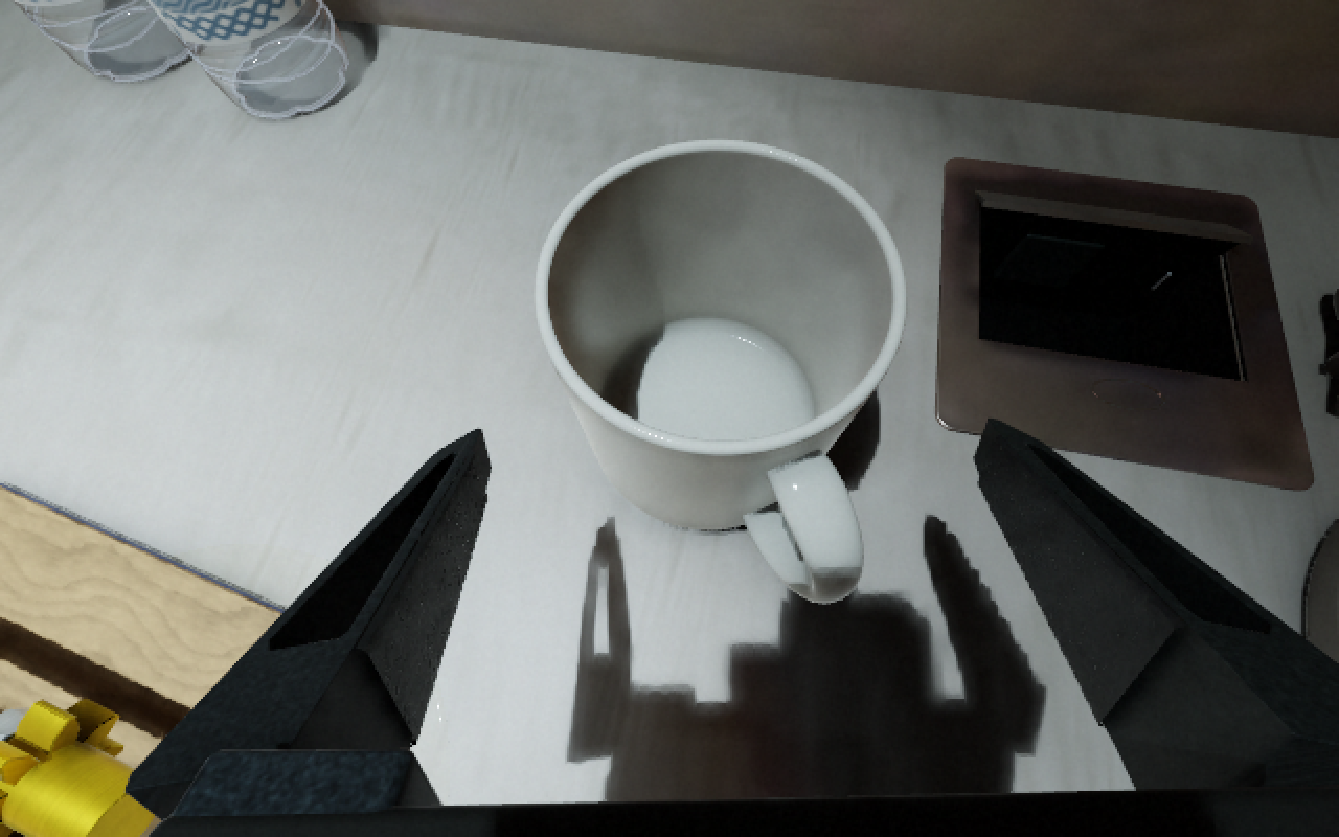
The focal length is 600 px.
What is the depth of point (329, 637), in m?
0.087
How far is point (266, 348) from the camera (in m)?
0.246
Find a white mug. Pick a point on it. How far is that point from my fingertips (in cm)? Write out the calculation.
Where the fingertips would meet: at (716, 452), depth ≈ 12.4 cm
White mug: at (739, 409), depth ≈ 22.6 cm
Ahead = object depth - fingertip depth = 22.6 - 12.4 = 10.2 cm
Right of the fingertips ≈ 1.7 cm
Down from the fingertips ≈ -1.0 cm
Distance = √(ahead² + right² + down²) = √(10.2² + 1.7² + (-1.0)²) = 10.4 cm
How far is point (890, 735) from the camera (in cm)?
18.9
